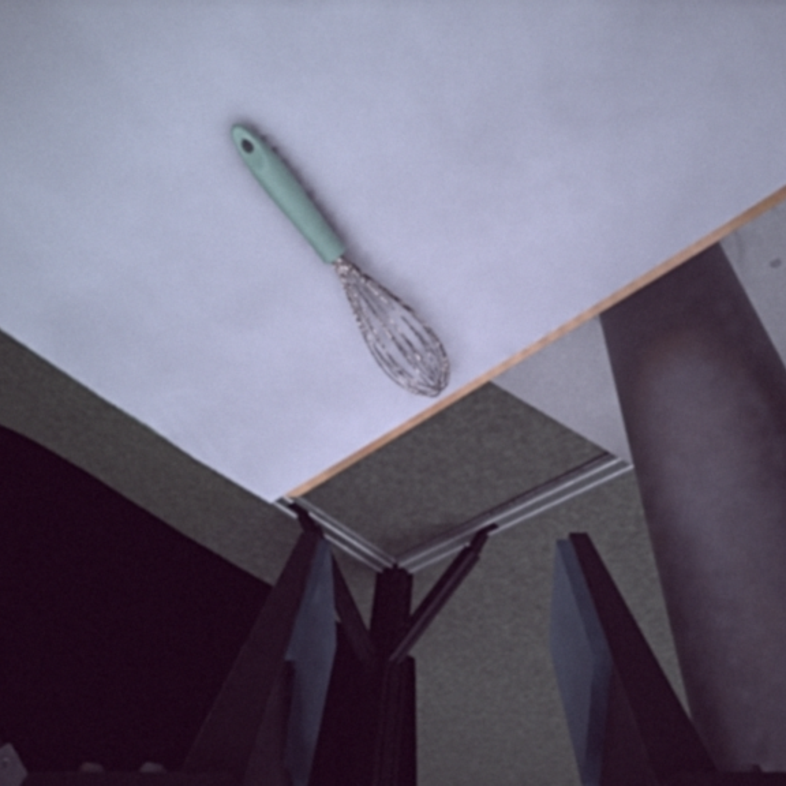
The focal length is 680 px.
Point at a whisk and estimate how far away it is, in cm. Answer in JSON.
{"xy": [272, 171], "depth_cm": 52.6}
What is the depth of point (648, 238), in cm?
57.2
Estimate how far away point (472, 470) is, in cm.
171.9
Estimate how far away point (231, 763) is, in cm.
9.2
